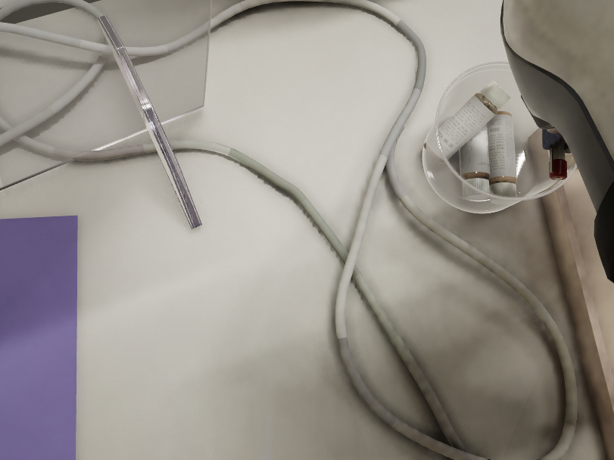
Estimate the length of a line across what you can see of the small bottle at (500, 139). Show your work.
True span ~ 6.3 cm
Opposite edges: (500, 111), (502, 182)
Apparent span = sqrt((502 - 500)**2 + (182 - 111)**2) = 71 px
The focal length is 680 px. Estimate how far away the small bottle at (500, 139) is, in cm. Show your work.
Depth = focal length * true span / apparent span = 680 * 6.3 / 71 = 60.3 cm
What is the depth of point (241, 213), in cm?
57.2
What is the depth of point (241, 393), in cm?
52.9
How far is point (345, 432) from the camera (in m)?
0.524
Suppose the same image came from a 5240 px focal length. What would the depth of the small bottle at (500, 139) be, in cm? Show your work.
Depth = focal length * true span / apparent span = 5240 * 6.3 / 71 = 465.0 cm
